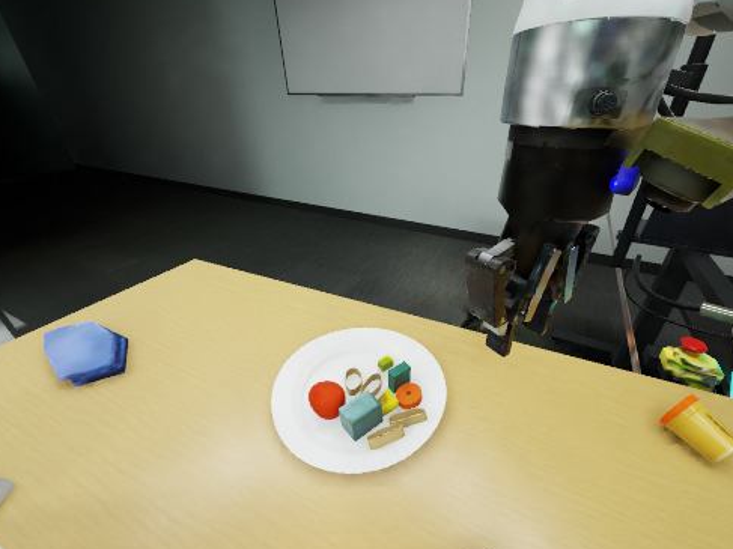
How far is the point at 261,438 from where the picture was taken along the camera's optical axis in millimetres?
378

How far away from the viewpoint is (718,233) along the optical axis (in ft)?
2.964

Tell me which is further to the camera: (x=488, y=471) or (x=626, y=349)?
(x=626, y=349)

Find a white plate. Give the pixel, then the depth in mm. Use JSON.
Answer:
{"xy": [297, 372], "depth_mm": 441}

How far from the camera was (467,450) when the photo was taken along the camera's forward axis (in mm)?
340

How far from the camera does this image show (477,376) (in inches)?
16.97

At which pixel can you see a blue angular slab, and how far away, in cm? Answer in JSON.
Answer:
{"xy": [86, 363], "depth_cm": 48.8}

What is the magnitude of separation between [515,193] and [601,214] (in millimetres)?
56

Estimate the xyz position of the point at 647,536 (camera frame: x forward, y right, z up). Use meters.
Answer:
(0.254, 0.259, -0.241)

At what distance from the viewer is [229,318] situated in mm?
594

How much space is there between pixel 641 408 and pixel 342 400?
15.11 inches

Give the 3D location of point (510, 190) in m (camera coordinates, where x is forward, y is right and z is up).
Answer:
(0.204, 0.100, 0.056)

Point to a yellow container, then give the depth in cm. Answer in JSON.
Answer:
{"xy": [697, 420], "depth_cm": 30.3}

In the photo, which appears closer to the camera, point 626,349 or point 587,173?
point 587,173

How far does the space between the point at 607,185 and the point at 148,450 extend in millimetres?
506

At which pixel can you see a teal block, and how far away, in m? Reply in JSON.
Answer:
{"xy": [358, 412], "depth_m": 0.355}

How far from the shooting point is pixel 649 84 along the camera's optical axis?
148mm

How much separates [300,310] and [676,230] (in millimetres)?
1256

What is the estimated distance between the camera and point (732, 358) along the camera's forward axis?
504 millimetres

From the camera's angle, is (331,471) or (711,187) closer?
(711,187)

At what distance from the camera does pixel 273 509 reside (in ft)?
1.017

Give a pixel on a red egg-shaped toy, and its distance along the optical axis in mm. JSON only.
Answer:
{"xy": [328, 397], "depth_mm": 369}
